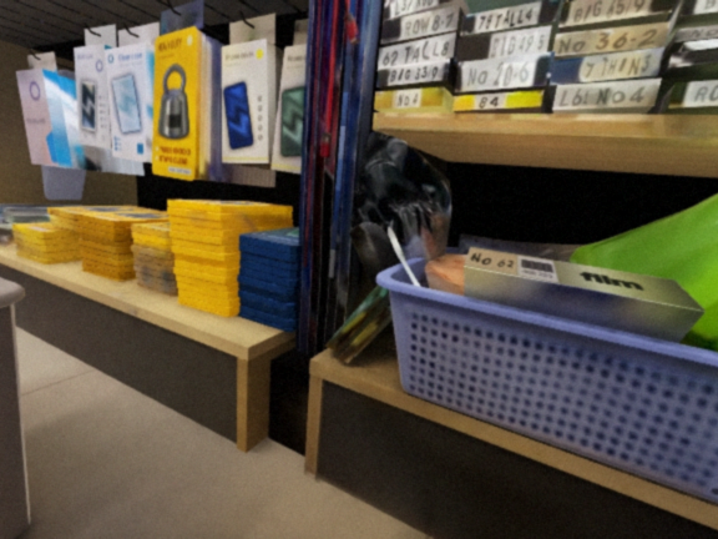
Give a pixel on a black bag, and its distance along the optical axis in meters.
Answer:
(395,169), 0.412 meters

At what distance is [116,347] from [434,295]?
56.3cm

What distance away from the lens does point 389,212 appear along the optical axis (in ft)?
1.346

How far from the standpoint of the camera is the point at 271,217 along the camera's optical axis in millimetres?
585

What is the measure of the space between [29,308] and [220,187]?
0.516 metres

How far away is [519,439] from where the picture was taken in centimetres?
30.1

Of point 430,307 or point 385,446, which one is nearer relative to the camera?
point 430,307

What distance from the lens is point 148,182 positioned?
1.230 m

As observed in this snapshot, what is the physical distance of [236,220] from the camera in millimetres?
509

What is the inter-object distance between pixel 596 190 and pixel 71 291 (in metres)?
0.922

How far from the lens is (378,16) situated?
1.287 ft

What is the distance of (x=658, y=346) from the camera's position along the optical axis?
214mm

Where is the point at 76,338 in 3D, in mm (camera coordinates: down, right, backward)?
(123, -500, -659)

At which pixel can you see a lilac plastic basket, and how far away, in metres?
[601, 403], 0.253 metres

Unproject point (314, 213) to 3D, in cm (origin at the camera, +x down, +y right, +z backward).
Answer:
(-6.9, -5.3, -44.2)

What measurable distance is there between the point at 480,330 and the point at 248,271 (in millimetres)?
339

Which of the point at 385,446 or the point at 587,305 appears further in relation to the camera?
the point at 385,446

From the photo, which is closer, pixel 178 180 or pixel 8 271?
pixel 8 271

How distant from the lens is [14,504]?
0.346 m
